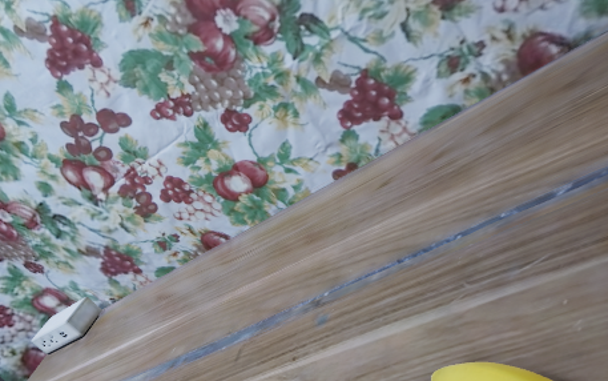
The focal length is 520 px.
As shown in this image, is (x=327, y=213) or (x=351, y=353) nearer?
(x=351, y=353)

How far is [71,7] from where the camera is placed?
72.4cm

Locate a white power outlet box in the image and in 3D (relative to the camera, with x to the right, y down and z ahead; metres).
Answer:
(79,320), at (-0.445, 0.258, 1.064)

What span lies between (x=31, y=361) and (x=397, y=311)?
104.4 centimetres

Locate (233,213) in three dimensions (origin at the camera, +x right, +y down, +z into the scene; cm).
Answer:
(-11.8, 3.9, 88.8)

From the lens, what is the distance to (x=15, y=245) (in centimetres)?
105.2

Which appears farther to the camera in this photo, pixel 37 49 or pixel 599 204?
pixel 37 49

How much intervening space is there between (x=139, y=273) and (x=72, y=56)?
1.458ft

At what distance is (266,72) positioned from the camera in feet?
2.372

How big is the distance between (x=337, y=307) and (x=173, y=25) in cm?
43.5

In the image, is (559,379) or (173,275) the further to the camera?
(173,275)

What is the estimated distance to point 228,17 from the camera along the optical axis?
69.1cm

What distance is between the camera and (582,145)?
463 mm

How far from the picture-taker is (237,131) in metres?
0.788

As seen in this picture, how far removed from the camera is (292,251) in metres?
0.711

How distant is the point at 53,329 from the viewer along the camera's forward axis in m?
1.070

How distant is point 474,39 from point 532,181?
24.6cm

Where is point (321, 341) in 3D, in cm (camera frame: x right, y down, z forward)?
(1.7, 14.7, 51.1)
